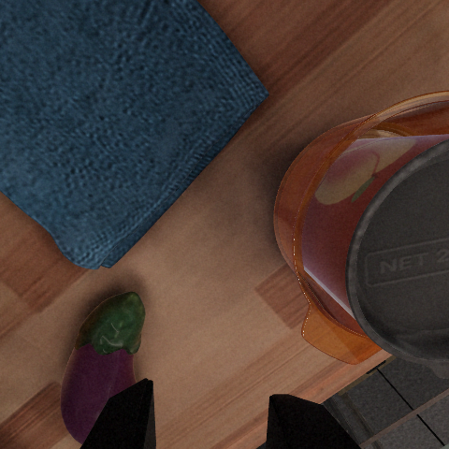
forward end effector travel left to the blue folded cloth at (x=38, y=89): 5.3 cm.
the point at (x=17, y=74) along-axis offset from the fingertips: 5.3 cm.
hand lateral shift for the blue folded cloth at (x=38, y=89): Left 6.2 cm.
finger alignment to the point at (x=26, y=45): Left 6.4 cm; up 10.7 cm.
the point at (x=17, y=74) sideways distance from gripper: Left 6.9 cm.
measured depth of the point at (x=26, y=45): 10.4 cm.
